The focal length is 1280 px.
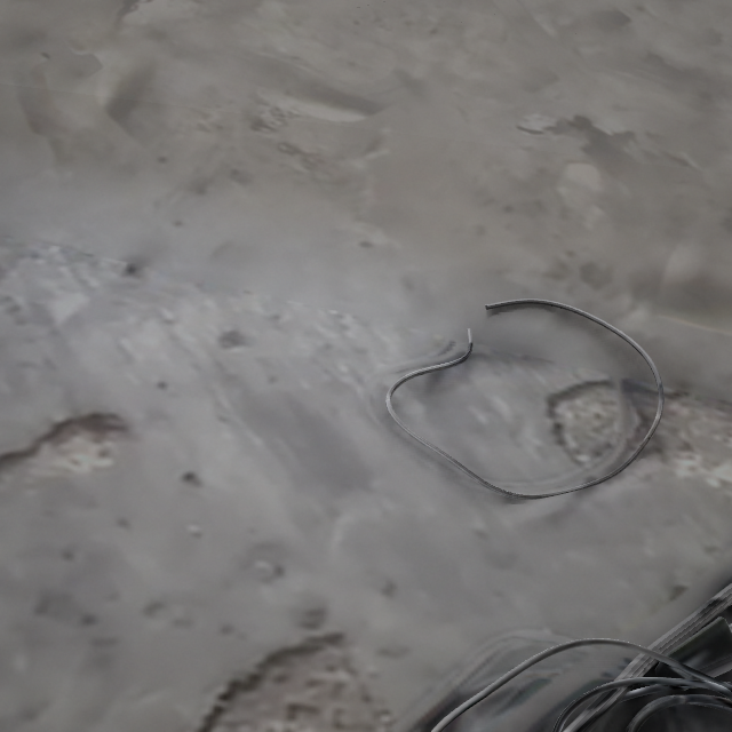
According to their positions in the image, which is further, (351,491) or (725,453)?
(725,453)

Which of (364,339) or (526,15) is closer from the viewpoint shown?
(364,339)

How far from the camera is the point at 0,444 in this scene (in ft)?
1.619

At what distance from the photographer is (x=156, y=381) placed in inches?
20.71

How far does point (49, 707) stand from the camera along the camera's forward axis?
1.396 feet

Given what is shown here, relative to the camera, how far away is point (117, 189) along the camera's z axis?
0.600 meters

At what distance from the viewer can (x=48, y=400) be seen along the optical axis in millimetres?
512

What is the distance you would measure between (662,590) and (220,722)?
6.92 inches

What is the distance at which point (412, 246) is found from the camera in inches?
23.71

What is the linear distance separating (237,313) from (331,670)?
0.176m

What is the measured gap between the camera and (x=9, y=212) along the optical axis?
22.91 inches

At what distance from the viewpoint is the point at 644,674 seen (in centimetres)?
45.8

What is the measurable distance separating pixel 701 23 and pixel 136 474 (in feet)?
1.505

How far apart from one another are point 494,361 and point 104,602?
0.662ft

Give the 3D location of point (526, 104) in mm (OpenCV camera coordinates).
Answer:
(86, -139, 681)

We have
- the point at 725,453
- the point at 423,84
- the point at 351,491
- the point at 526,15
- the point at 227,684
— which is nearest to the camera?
the point at 227,684

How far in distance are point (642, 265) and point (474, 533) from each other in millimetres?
188

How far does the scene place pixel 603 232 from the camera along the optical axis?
626 millimetres

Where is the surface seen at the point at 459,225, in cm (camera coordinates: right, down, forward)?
(4.5, -6.7, 61.5)

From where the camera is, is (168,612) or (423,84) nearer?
(168,612)

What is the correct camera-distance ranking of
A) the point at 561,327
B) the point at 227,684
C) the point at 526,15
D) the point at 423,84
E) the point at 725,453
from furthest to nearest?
the point at 526,15 > the point at 423,84 > the point at 561,327 > the point at 725,453 > the point at 227,684

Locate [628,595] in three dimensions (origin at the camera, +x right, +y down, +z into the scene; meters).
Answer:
(0.099, 0.087, 0.485)

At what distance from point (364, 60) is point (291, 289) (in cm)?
17.5
